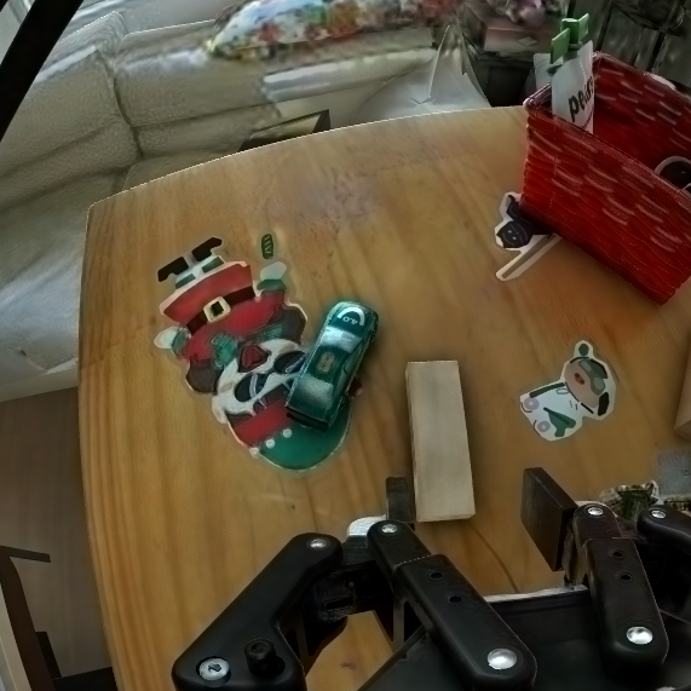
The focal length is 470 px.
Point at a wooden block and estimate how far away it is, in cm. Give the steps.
Position in the image: (431, 385)
Edges: (433, 361), (446, 520)
Size in the image = √((446 − 433)² + (520 − 361)²) = 160 px
True size ≈ 7.6 cm
Distance = focal length × true size ÷ size in the image = 470 × 7.6 ÷ 160 = 22.3 cm
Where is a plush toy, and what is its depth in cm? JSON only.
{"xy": [525, 13], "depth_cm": 99.7}
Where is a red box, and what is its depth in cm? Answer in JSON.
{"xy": [614, 212], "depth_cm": 22.4}
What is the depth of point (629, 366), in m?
0.237
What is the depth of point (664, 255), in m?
0.216
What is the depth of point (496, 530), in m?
0.211
